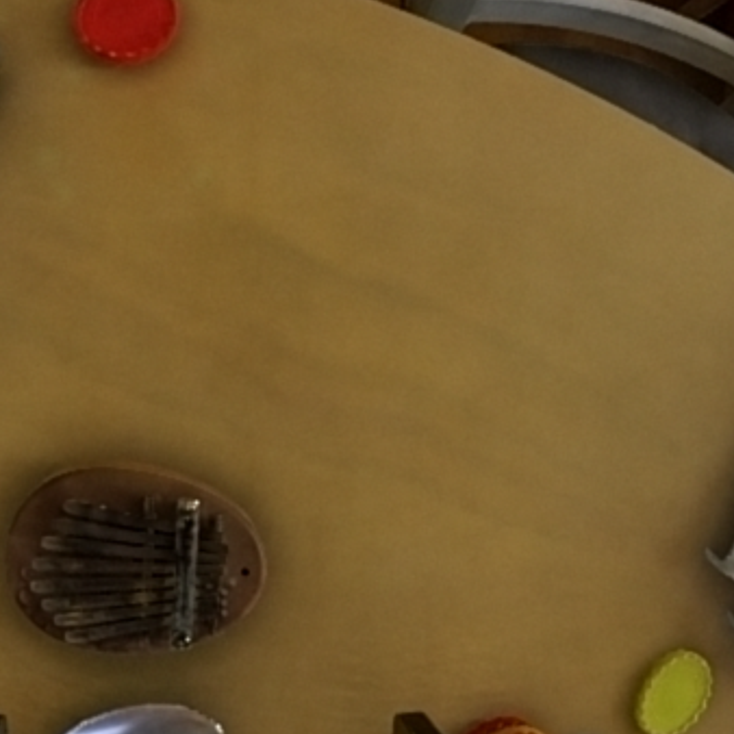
Query: How much distance separates the camera from the red chip at column 148, row 9, in millimetres? Digits only.
Result: 193
Query: Is the distance from the camera to point column 659, row 40 greater than the distance to point column 576, row 100? (Y/N)
Result: Y
Query: I'd like the distance from the camera to point column 342, row 98. Answer in millimetres. Digits only.
Result: 210
Query: What's the depth of point column 348, row 422 in this frame, in millimetres? Digits only.
Result: 206
Query: What's the range from the camera to the yellow chip at column 669, row 689, in millimetres? Digits only.
Result: 224
Query: the depth at point column 498, row 124, in millimetres? Digits only.
Result: 222
